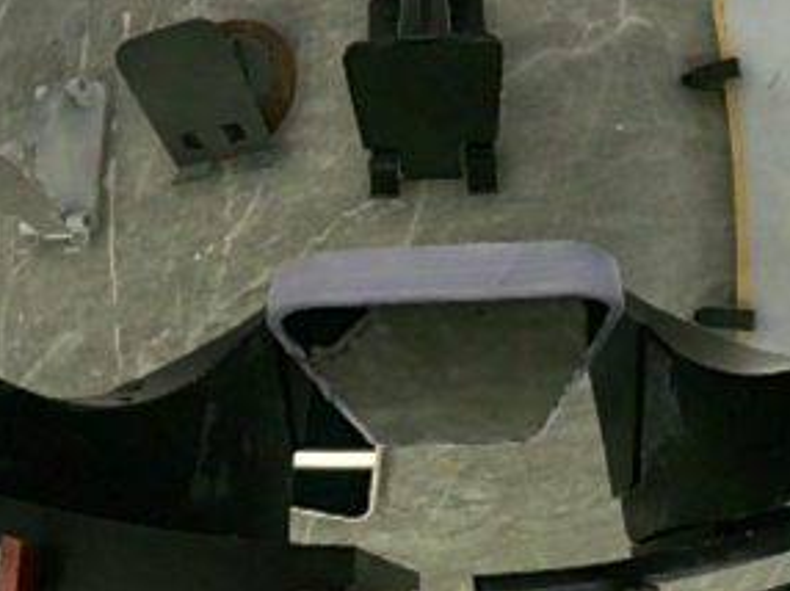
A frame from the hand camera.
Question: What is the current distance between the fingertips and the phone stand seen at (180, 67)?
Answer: 198 millimeters, roughly.

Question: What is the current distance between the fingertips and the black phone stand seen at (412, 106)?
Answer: 122 millimeters, roughly.

